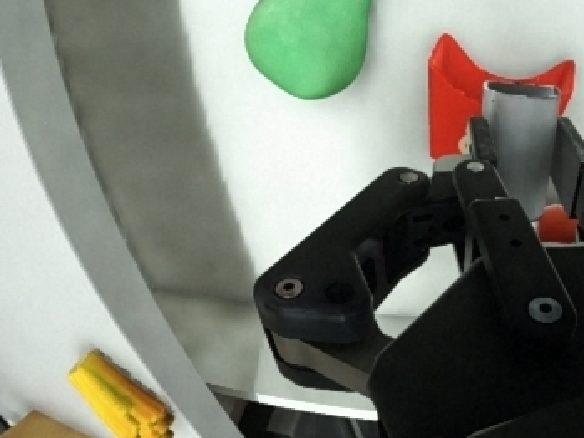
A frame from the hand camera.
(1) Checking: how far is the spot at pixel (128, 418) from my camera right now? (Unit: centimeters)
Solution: approx. 22.0 centimeters
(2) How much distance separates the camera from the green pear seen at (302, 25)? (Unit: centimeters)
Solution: approx. 19.6 centimeters
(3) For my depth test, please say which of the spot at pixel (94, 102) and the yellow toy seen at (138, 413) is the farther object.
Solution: the spot at pixel (94, 102)
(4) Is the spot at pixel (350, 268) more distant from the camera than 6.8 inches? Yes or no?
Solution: no
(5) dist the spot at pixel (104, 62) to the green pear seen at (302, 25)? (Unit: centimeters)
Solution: approx. 20.4 centimeters
